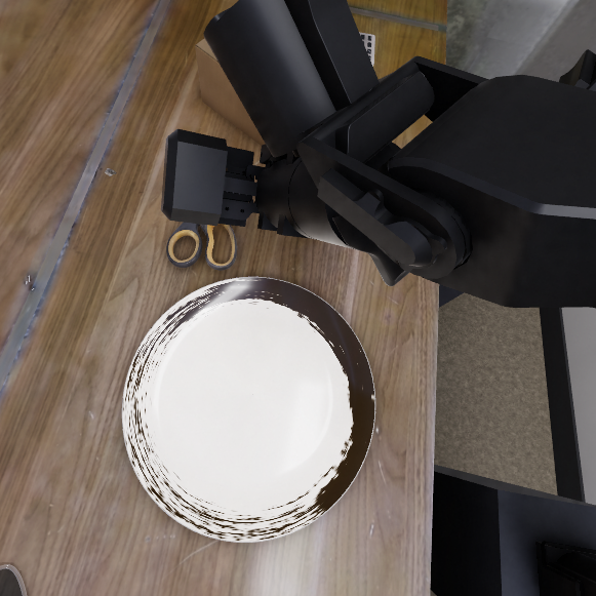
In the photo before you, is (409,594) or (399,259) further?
(409,594)

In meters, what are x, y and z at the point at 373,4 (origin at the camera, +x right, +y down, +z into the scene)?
(0.135, -0.525, 0.624)

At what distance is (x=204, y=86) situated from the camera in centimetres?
47.8

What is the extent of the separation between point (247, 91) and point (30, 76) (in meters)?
0.545

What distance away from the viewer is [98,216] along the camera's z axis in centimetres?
43.6

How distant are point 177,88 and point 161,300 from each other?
0.329m

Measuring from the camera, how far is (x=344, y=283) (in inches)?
17.63

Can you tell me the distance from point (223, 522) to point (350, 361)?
200mm

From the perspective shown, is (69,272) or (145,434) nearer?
(145,434)

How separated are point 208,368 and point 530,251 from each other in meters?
0.343

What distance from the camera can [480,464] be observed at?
1.247m

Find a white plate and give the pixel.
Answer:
[228,424]

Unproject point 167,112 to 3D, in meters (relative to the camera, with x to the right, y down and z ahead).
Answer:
(-0.188, -0.267, 0.499)

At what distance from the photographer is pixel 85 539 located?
33.6cm

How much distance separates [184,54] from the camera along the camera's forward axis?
53.6 centimetres

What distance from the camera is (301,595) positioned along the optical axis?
344 mm

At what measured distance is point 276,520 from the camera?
35.0 cm

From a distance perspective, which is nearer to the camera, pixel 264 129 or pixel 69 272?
pixel 264 129
